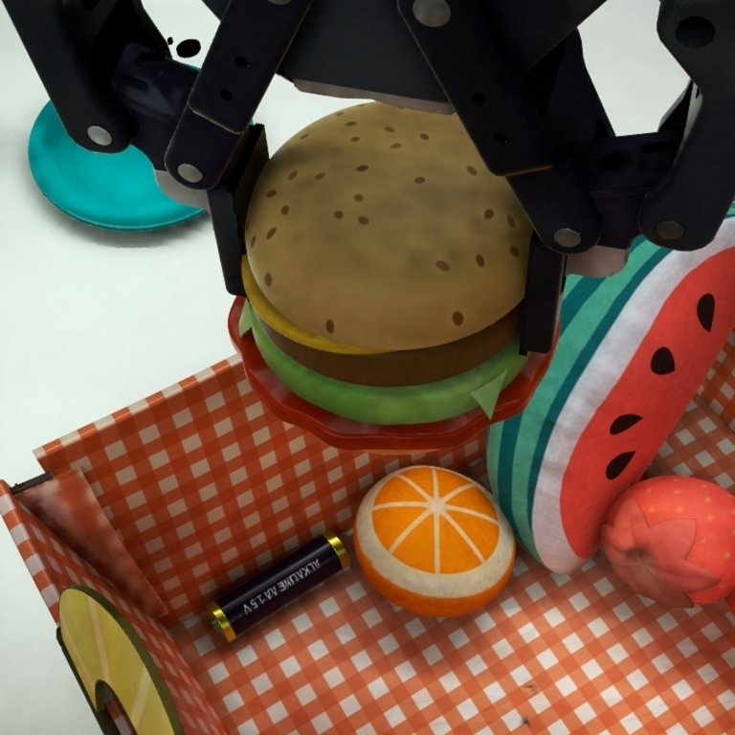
Point <36, 210> and the battery at <318, 555> differ in depth, and the closer of them is the battery at <318, 555>.
The vector from the orange slice plush at <447, 534> to point <140, 701> has a length of 13.2cm.
The actual distance between the strawberry plush at <642, 546> and the battery at <318, 555> is close to 10.7cm.
The z-distance from the camera to the strawberry plush at <642, 546> is 36.3cm.
The camera sees the orange slice plush at <447, 534> at a depth of 36.6cm.
From the camera's viewpoint, the farther of point <169, 384> and point <253, 566> is point <169, 384>.
Comparing point <726, 37> and point <62, 97>, the more distant object is point <62, 97>.
Between point <140, 701> and point <43, 274>, the one that comes first in depth is point <140, 701>.
